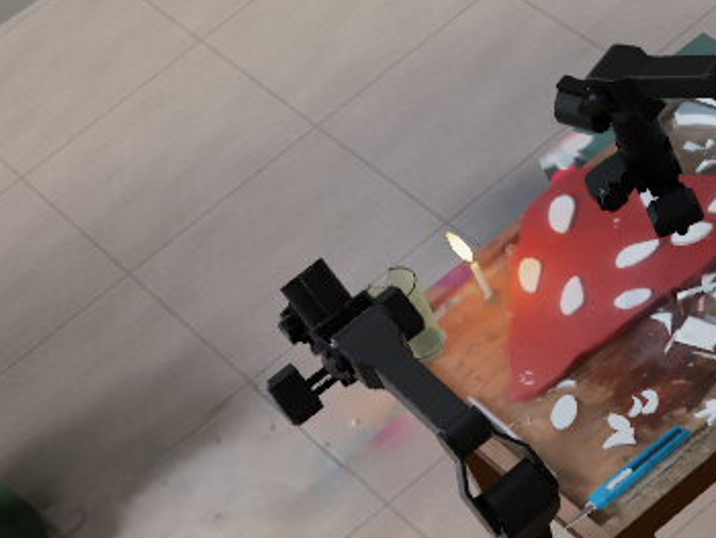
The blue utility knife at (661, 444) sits 3.4 meters from the camera.
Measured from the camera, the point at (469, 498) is 2.9 meters away.
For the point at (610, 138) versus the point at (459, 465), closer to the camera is the point at (459, 465).
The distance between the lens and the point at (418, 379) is 3.0 meters.
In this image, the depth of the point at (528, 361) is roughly 3.6 meters.
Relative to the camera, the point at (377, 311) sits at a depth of 3.1 meters.
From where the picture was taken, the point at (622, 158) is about 3.5 meters away.
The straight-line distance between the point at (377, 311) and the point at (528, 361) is 0.6 meters.
